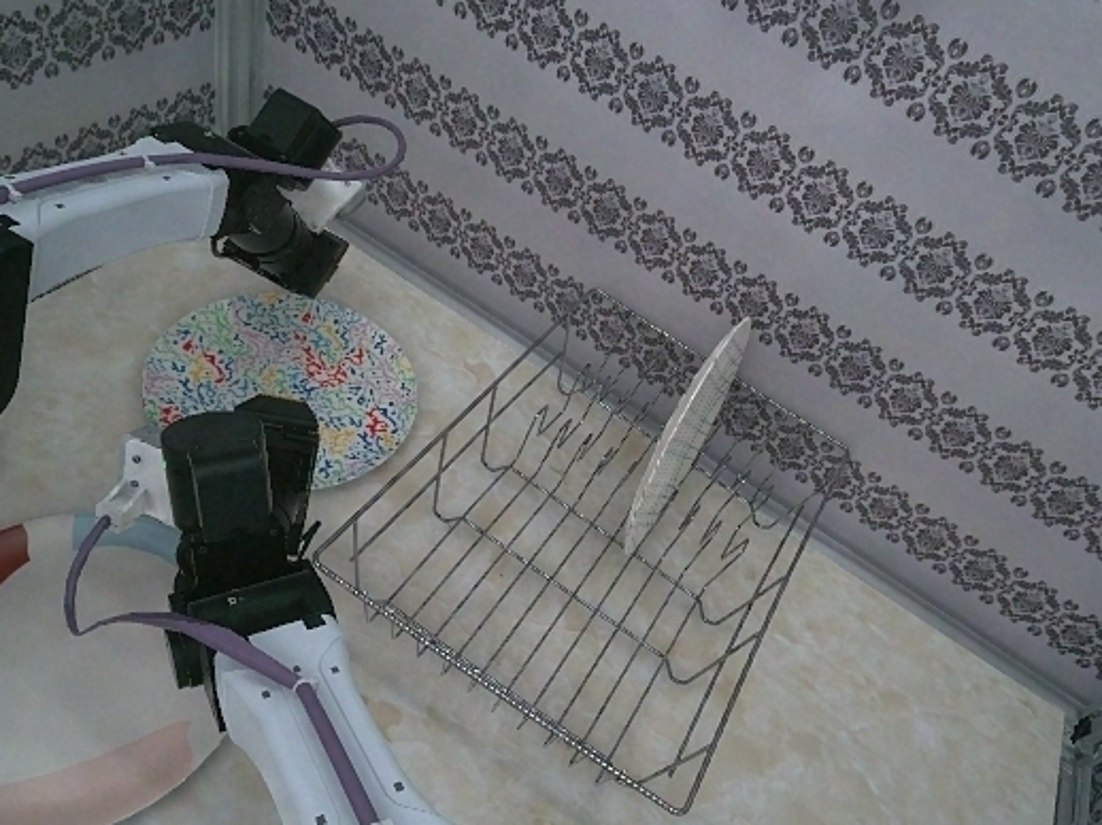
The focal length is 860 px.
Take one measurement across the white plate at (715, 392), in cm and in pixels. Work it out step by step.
True size ~ 24.3 cm
Edges: (625, 552), (740, 321)
Apparent size = sqrt((740 - 625)**2 + (552 - 321)**2) = 258 px
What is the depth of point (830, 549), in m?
0.982
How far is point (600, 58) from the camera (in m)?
0.792
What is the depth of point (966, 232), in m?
0.731
